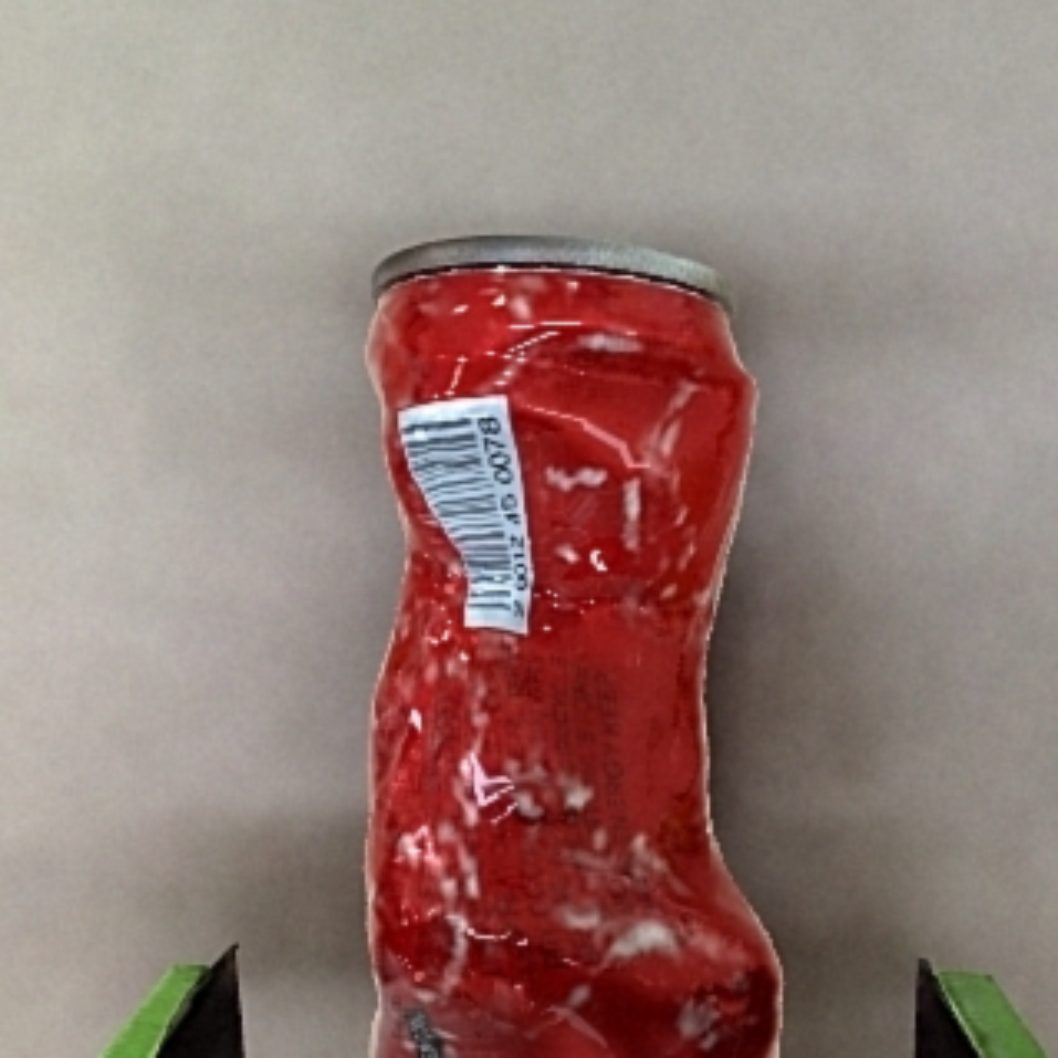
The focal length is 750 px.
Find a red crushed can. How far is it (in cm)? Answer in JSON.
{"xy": [592, 960], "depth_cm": 8.7}
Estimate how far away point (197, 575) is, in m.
0.132
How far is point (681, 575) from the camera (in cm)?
10.1
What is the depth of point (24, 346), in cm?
13.2
